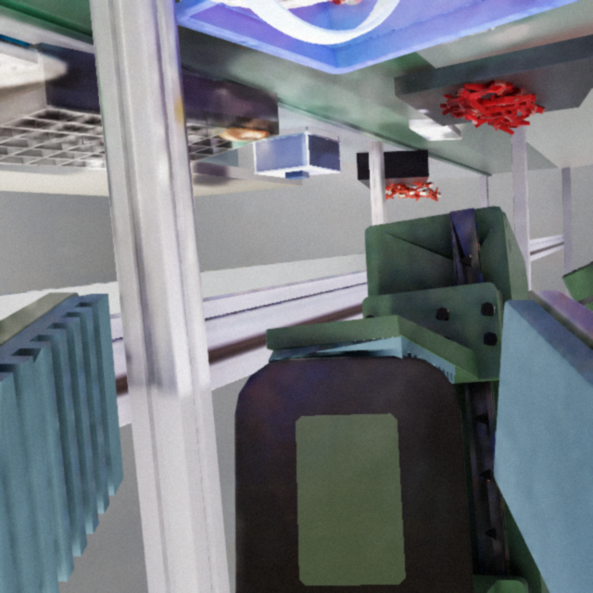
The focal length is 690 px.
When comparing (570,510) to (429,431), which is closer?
(570,510)

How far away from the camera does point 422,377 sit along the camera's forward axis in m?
0.111

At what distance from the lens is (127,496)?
3.835 ft

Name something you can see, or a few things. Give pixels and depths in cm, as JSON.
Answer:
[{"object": "grey aluminium post", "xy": [169, 391], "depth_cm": 48.9}]

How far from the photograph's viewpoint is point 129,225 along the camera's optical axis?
49.1cm

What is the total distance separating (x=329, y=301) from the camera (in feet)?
2.920

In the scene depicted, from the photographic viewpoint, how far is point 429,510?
0.350 ft

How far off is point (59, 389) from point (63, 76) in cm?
121.7

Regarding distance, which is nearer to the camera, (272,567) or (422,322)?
(272,567)

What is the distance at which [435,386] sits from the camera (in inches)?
4.36

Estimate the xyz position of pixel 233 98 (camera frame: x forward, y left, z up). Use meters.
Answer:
(1.496, 0.137, 0.428)

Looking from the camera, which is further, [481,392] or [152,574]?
[152,574]

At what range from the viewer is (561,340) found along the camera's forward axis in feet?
0.210

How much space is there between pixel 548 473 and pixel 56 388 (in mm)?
47

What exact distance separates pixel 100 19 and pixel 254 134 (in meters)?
1.069

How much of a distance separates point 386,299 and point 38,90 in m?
1.101

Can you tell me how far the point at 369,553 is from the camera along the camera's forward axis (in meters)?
0.106

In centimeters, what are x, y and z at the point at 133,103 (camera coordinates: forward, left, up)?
(48.0, 11.3, 13.4)
